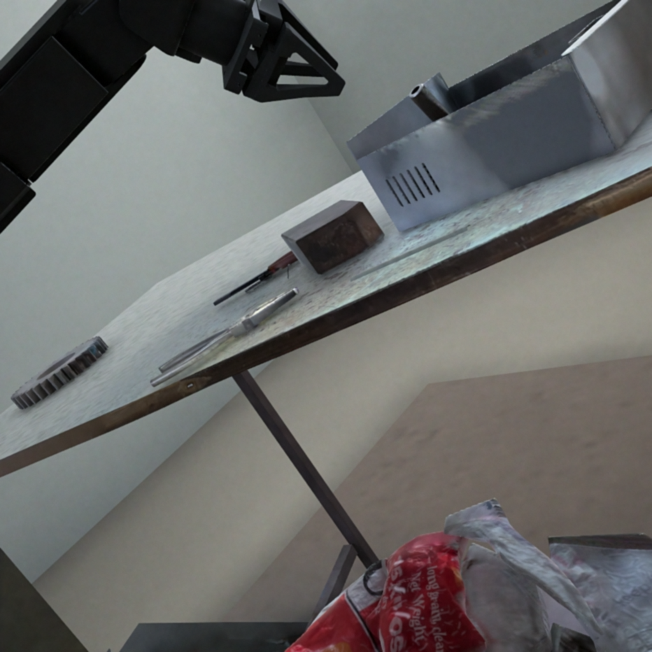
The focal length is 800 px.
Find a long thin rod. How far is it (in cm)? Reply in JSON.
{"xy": [369, 270], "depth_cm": 62.4}
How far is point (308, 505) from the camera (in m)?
2.22
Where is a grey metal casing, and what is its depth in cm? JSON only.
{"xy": [498, 122], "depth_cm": 57.1}
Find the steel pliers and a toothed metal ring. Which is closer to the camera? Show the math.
Steel pliers: pixel (270, 305), depth ~ 68.6 cm
Toothed metal ring: pixel (49, 375), depth ~ 101.3 cm
Depths: 68.6 < 101.3
Closer to the camera: steel pliers
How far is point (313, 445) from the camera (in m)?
2.57
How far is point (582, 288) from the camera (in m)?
2.45
